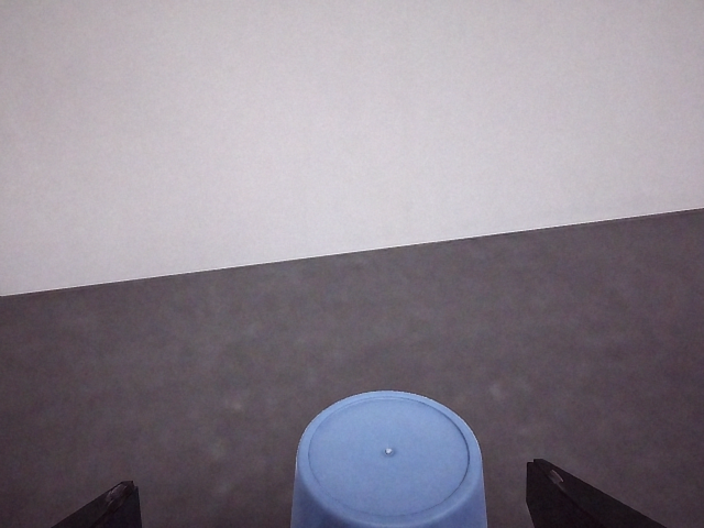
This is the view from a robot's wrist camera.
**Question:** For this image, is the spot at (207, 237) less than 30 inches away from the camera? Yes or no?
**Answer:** Yes

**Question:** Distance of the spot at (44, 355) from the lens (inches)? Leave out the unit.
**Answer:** 16.6

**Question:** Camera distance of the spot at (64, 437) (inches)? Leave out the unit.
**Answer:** 13.9

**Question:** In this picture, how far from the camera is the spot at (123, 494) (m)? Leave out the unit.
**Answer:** 0.112

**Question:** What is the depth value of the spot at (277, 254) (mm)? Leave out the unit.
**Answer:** 533

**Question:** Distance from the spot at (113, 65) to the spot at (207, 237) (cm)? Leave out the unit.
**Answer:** 14.7

